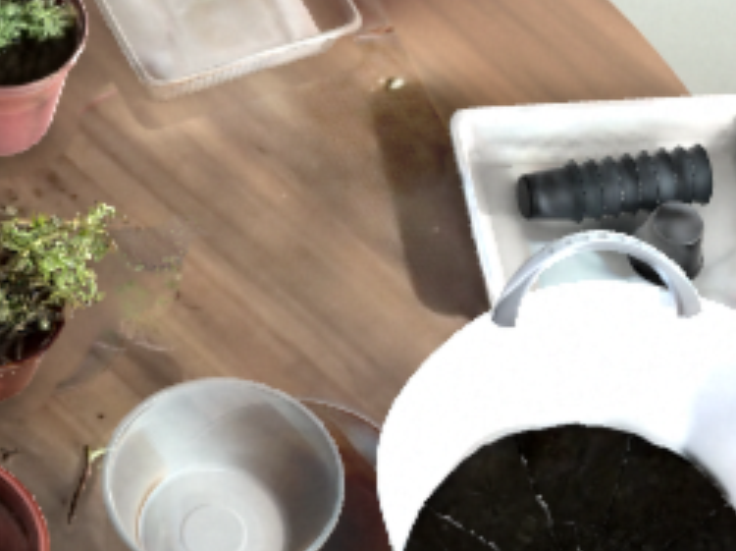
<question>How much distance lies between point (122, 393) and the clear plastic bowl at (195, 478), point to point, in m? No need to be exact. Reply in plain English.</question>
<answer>Measured in 3D, the distance from point (122, 393) to the clear plastic bowl at (195, 478) is 0.1 m.</answer>
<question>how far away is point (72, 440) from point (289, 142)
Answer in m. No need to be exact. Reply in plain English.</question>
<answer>The distance of point (289, 142) from point (72, 440) is about 0.3 m.</answer>
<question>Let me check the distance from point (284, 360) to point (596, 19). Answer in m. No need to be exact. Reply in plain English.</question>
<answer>The distance of point (284, 360) from point (596, 19) is about 0.4 m.</answer>
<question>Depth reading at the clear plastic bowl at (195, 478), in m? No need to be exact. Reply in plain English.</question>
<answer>From the viewpoint of this photo, the clear plastic bowl at (195, 478) is 2.0 m away.</answer>
